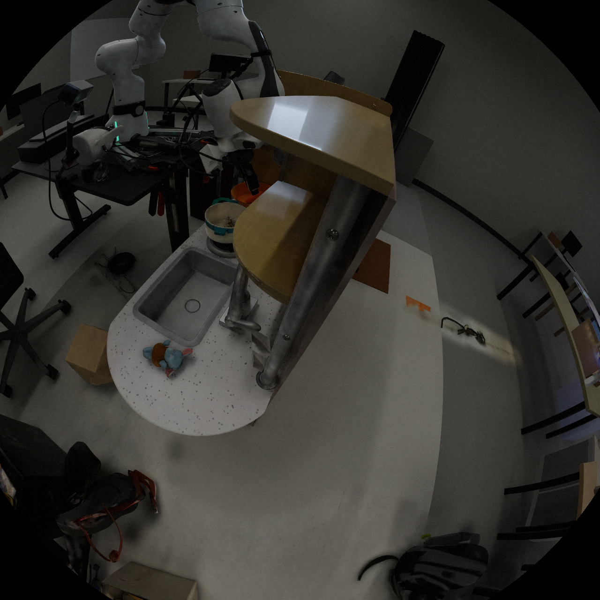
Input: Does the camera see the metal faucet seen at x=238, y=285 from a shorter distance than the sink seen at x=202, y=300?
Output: Yep.
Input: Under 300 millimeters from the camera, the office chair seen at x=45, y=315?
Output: Nope.
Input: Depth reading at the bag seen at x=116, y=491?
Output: 439 millimeters from the camera.
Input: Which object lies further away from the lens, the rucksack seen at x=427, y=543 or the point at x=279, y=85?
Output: The rucksack seen at x=427, y=543, it's more distant.
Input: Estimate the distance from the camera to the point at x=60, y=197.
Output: The depth is 463 millimeters.
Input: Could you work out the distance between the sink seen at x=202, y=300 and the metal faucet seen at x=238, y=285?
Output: Just about 304 millimeters.
